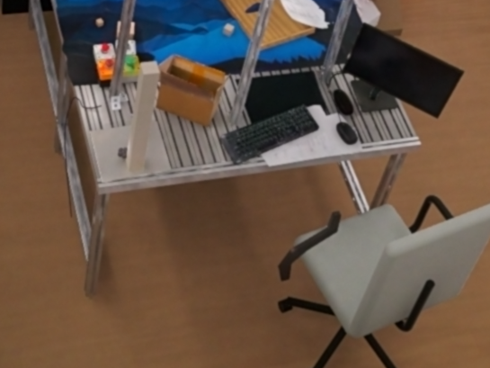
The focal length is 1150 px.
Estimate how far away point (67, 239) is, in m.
4.58
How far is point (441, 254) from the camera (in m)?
3.80
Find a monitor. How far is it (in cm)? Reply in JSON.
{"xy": [413, 76], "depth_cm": 418.8}
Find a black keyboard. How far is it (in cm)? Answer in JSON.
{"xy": [280, 133], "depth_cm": 414.7}
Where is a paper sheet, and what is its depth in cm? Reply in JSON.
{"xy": [295, 9], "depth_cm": 455.7}
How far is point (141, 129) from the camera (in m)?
3.77
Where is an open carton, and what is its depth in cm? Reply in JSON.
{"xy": [191, 85], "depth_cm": 401.6}
